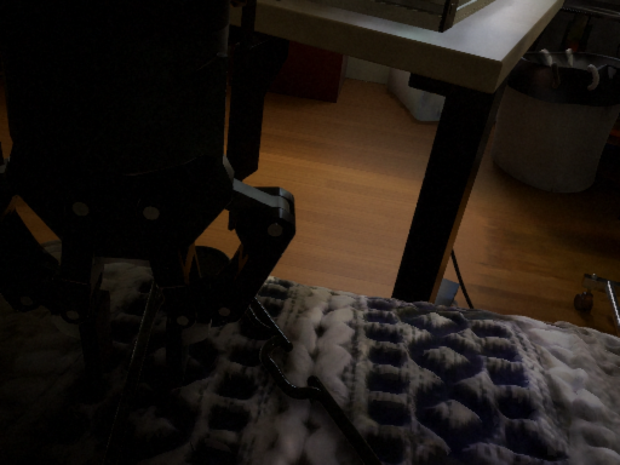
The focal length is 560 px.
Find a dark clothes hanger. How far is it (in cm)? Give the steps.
Location: (280, 380)
Edges: (294, 399), (319, 379)
Size in pixels = √((319 - 294)² + (399 - 379)²) = 32 px
Physical size ≈ 1.6 cm
Depth = focal length · physical size / size in pixels = 560 · 1.6 / 32 = 28.0 cm
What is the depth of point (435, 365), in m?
0.311
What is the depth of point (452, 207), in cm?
77.3
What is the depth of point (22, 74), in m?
0.165
